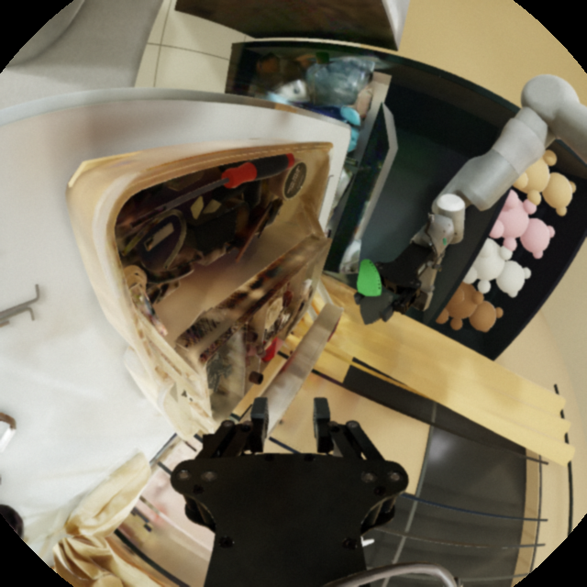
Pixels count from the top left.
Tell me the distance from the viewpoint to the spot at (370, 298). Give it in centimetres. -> 36.3 centimetres
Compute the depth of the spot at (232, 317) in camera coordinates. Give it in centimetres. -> 21.4 centimetres
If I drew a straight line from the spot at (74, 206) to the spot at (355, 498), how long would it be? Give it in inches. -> 8.5 inches
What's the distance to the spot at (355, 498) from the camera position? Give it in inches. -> 2.5 inches
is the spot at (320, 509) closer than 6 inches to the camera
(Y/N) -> Y
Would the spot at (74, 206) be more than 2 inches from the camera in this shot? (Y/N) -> Y
